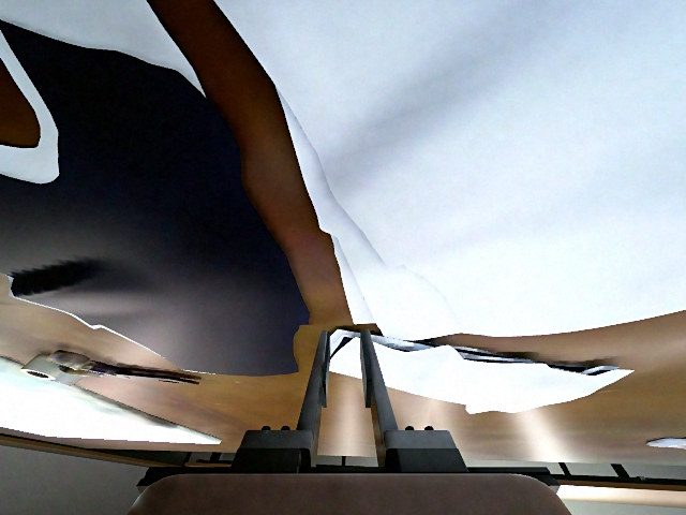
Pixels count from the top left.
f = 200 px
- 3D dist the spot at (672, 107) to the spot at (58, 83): 37 cm
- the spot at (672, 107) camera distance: 11 cm
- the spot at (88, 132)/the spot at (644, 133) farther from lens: the spot at (88, 132)
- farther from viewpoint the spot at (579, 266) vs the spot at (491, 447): the spot at (491, 447)
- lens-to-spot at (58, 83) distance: 13 cm
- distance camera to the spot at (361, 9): 10 cm
